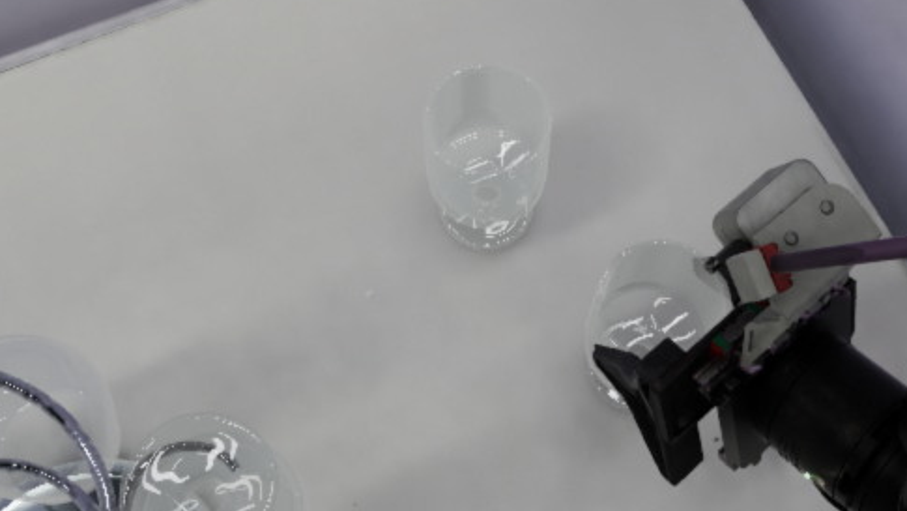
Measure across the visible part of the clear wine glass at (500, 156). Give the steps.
Real size ~ 6.5 cm
Edge pixels: (426, 156), (547, 156)
Apparent size = 547 - 426 = 121 px
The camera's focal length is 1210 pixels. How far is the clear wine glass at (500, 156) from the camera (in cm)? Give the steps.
Depth = focal length * real size / apparent size = 1210 * 6.5 / 121 = 65.0 cm
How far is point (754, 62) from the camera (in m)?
0.791
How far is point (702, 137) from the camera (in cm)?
76.9
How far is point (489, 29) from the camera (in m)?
0.792
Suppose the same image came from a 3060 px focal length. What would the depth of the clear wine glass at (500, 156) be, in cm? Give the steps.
Depth = focal length * real size / apparent size = 3060 * 6.5 / 121 = 164.4 cm
